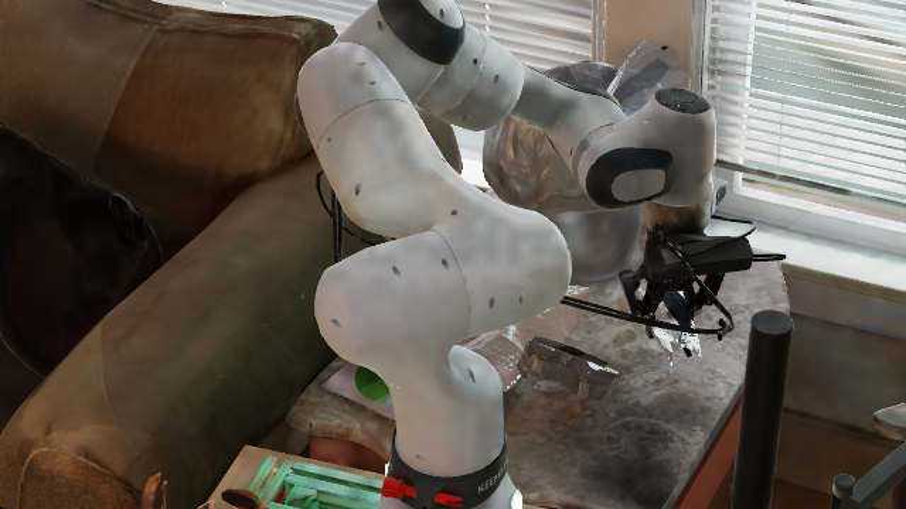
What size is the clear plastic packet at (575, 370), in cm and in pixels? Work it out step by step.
Physical size: about 12.7 cm
Endpoints: (522, 354), (611, 382)
Size in the image = sqrt((611 - 522)^2 + (382 - 354)^2) = 93 px
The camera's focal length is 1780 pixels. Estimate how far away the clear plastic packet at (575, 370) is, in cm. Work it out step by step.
Depth = focal length * physical size / size in the image = 1780 * 12.7 / 93 = 243.1 cm
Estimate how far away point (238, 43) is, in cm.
264.8
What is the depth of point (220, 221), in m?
2.547
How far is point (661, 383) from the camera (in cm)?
242.7
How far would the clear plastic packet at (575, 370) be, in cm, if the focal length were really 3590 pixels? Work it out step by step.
Depth = focal length * physical size / size in the image = 3590 * 12.7 / 93 = 490.2 cm
